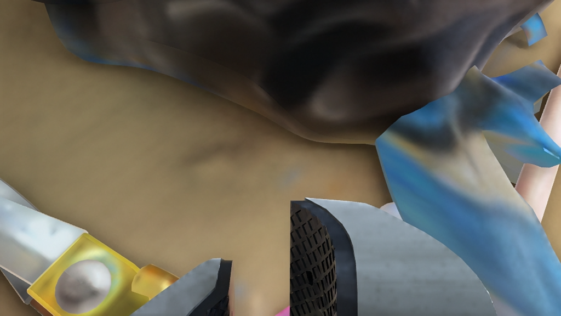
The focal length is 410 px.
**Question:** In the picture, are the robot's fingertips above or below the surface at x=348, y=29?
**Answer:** below

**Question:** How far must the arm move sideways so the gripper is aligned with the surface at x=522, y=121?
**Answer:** 77 mm right

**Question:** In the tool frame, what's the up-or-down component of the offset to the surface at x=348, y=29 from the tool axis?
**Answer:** 56 mm up

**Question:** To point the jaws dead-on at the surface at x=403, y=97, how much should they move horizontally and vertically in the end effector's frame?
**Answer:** 40 mm right, 37 mm up

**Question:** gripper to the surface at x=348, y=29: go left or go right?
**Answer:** right

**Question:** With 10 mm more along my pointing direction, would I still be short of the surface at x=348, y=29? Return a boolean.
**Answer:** true

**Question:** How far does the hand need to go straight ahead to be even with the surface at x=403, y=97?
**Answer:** 37 mm

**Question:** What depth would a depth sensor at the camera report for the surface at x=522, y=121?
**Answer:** 124 mm

